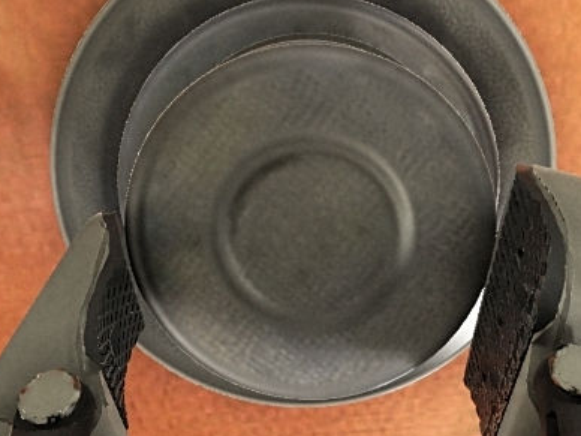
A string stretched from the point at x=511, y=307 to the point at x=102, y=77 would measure 11.4 cm.
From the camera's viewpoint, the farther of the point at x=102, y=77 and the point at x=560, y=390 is the point at x=102, y=77.
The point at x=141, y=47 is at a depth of 15.9 cm.
